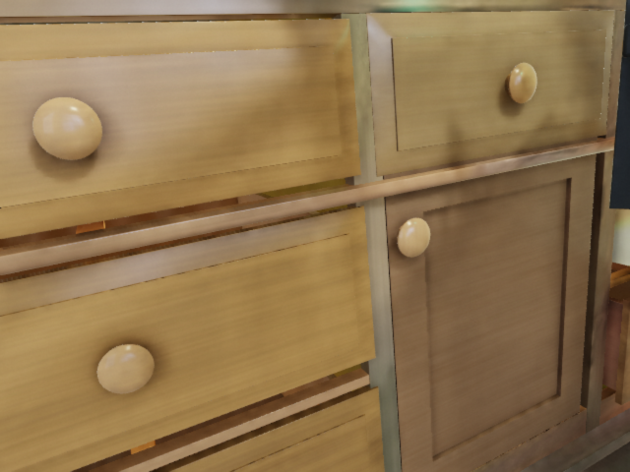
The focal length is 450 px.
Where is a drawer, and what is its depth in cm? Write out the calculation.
Position in the image: (521, 80)
Endpoints: (489, 11), (491, 155)
Apparent size = √((491 − 489)² + (155 − 11)²) = 144 px
Real size ≈ 16.4 cm
Distance = focal length × real size / apparent size = 450 × 16.4 / 144 = 51.2 cm
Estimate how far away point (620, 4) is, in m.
0.62
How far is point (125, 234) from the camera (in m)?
0.38
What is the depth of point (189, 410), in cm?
44.9
